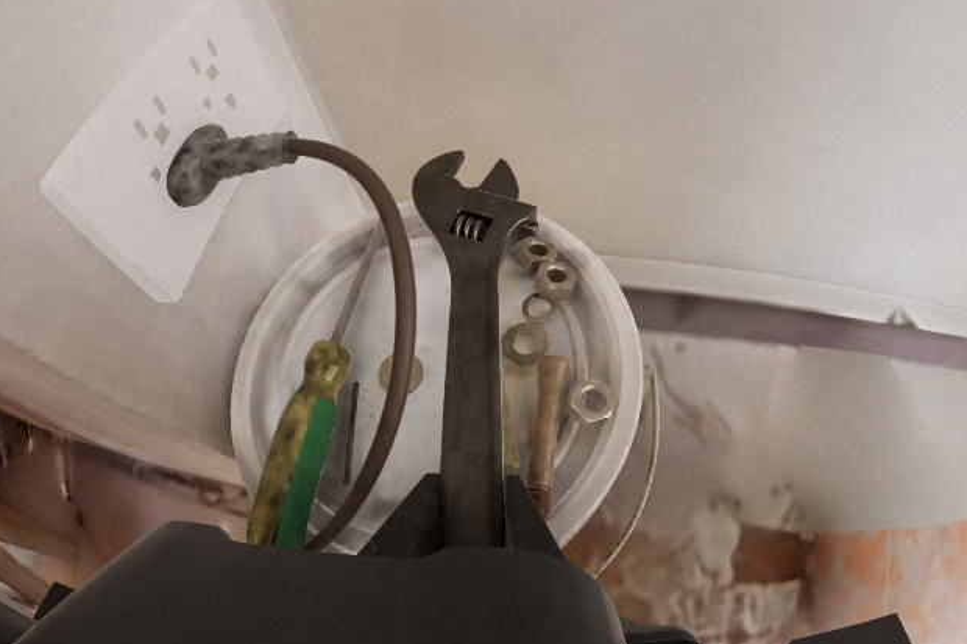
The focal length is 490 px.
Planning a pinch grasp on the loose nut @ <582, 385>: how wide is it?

That'd be about 18 mm.

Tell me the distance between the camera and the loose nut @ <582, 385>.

Depth: 180 mm.

